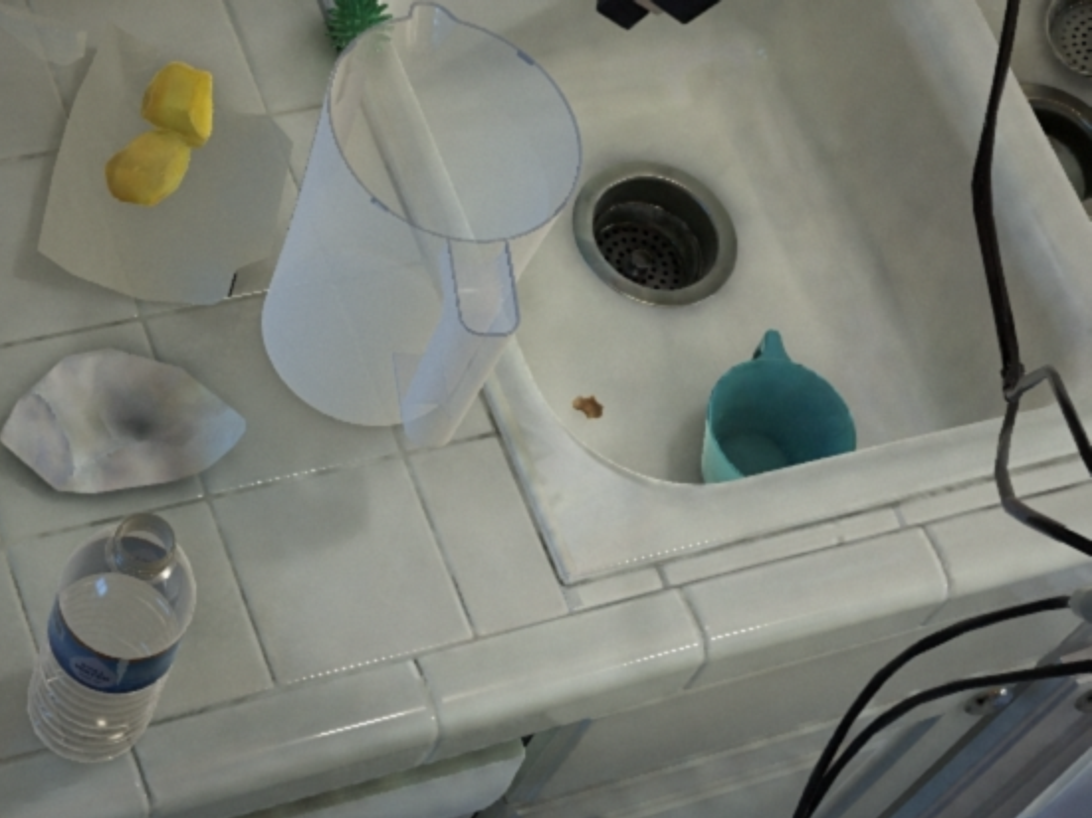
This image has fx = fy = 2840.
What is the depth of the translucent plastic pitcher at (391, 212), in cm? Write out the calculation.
Actual span ~ 12.0 cm
Opposite edges: (303, 176), (524, 268)
Apparent span = sqrt((524 - 303)**2 + (268 - 176)**2) = 239 px
Depth = focal length * actual span / apparent span = 2840 * 12.0 / 239 = 142.6 cm
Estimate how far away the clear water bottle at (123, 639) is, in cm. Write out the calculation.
Actual span ~ 6.0 cm
Opposite edges: (49, 618), (176, 655)
Apparent span = sqrt((176 - 49)**2 + (655 - 618)**2) = 132 px
Depth = focal length * actual span / apparent span = 2840 * 6.0 / 132 = 129.1 cm
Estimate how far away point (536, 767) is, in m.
1.625
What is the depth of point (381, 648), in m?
1.474
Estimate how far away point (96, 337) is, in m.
1.517
